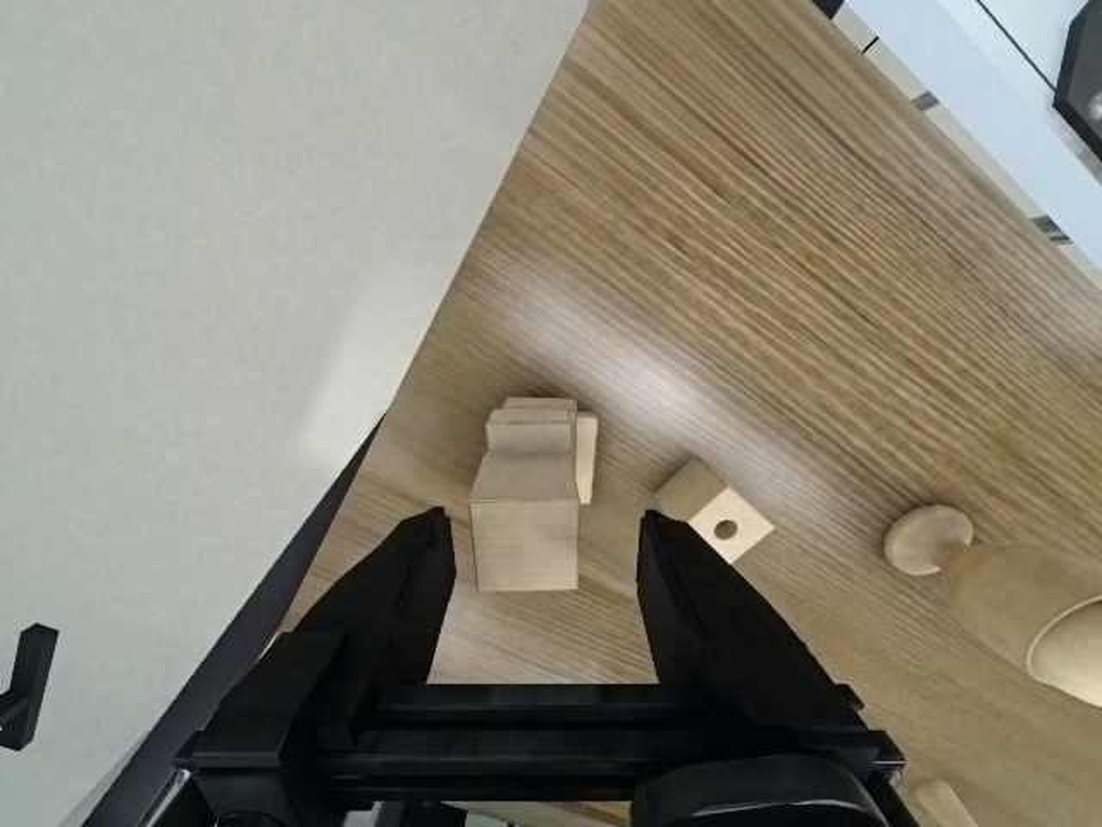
The distance of the wooden egg cup located at [1021, 588] from the wooden block located at [541, 426] is about 19.3 centimetres.
Looking through the camera, the wooden block located at [541, 426] is about 11.0 centimetres away.
The wooden cube located at [517, 495] measures 2.9 centimetres across.
End to end, the wooden cube located at [517, 495] spans about 4.1 centimetres.
